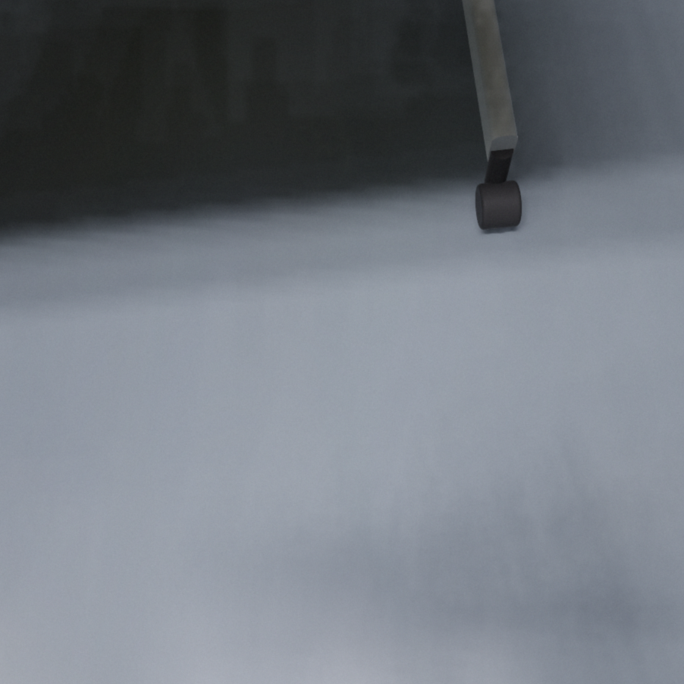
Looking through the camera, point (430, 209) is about 790 mm away.
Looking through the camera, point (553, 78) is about 838 mm away.
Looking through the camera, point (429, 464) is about 694 mm away.
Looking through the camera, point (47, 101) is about 881 mm away.
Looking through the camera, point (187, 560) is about 678 mm away.
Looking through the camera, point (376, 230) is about 786 mm away.
